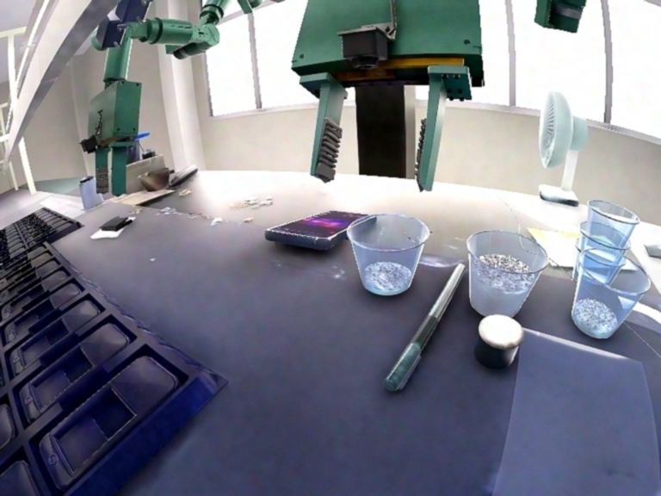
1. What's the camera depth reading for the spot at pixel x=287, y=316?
About 22 cm.
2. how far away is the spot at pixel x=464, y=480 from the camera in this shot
About 10 cm.
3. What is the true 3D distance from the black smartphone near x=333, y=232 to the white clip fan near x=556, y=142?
About 43 cm.
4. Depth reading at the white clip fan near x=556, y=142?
About 41 cm.
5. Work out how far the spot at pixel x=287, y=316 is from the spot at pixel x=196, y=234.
About 22 cm.
